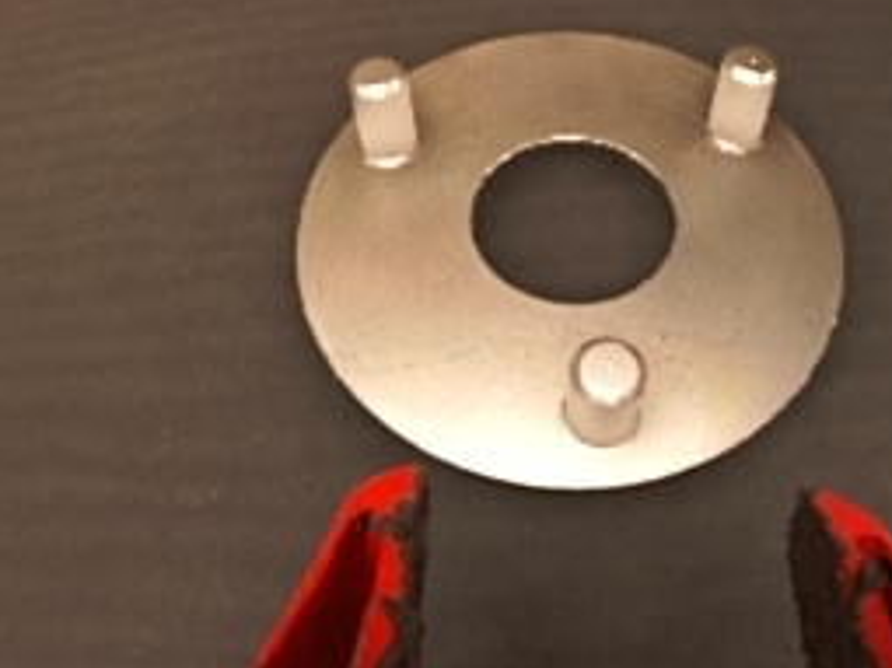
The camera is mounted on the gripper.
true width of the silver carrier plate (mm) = 133
